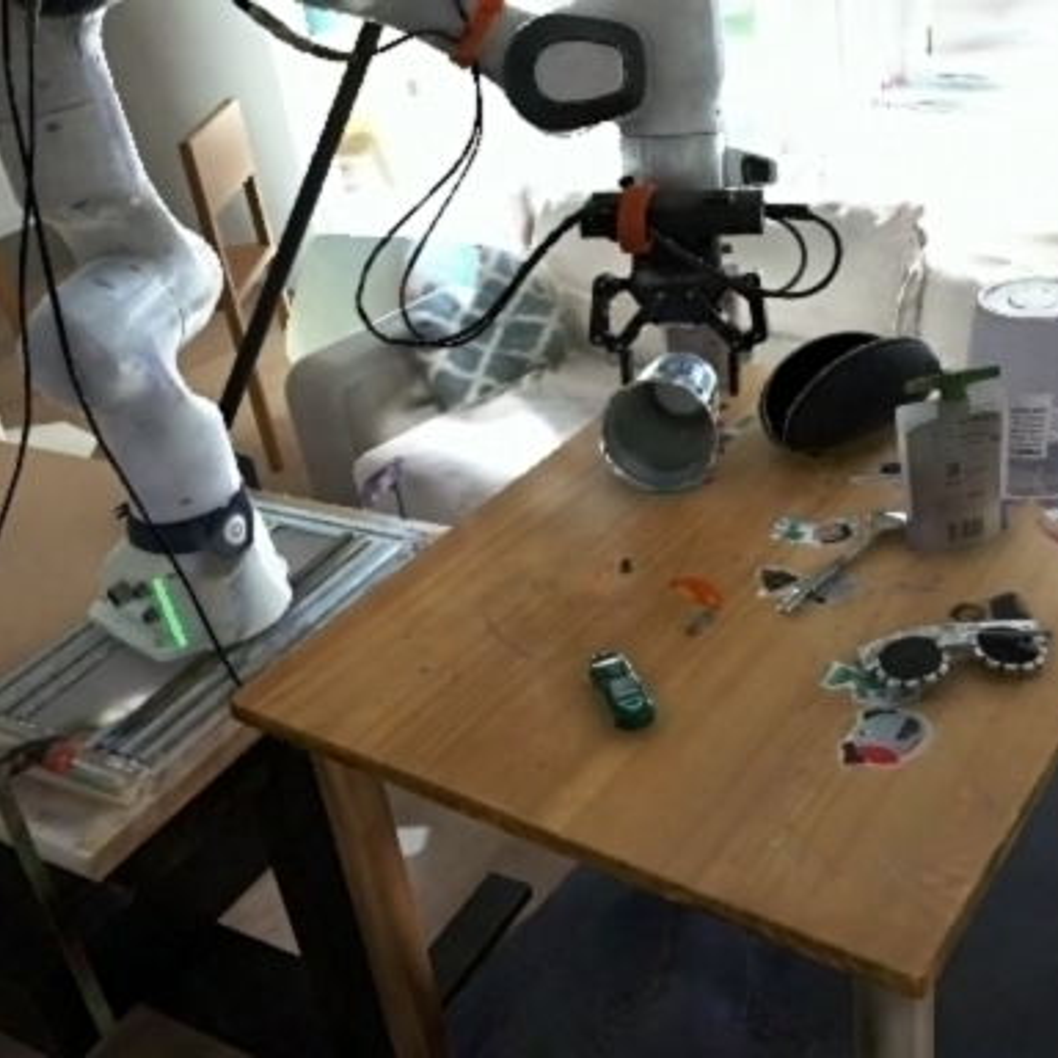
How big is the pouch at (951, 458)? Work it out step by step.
True size: about 13.4 cm
Endpoints: (951, 369), (951, 553)
Size in pixels = 553 - 369 = 184 px
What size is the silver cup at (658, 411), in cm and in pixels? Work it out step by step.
True size: about 11.5 cm
Endpoints: (658, 358), (658, 493)
Size in pixels = 493 - 358 = 135 px
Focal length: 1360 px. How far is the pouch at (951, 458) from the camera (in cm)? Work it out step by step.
Distance from the camera = focal length * true size / size in pixels = 1360 * 13.4 / 184 = 99.0 cm
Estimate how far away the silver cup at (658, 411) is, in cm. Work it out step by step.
Distance from the camera = focal length * true size / size in pixels = 1360 * 11.5 / 135 = 115.9 cm
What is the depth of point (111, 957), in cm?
177.0
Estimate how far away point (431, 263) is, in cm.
293.9
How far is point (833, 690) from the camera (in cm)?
85.5
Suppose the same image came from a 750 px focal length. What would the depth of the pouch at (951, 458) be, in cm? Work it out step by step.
Distance from the camera = focal length * true size / size in pixels = 750 * 13.4 / 184 = 54.6 cm
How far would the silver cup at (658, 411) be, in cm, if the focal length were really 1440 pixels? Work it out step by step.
Distance from the camera = focal length * true size / size in pixels = 1440 * 11.5 / 135 = 122.7 cm
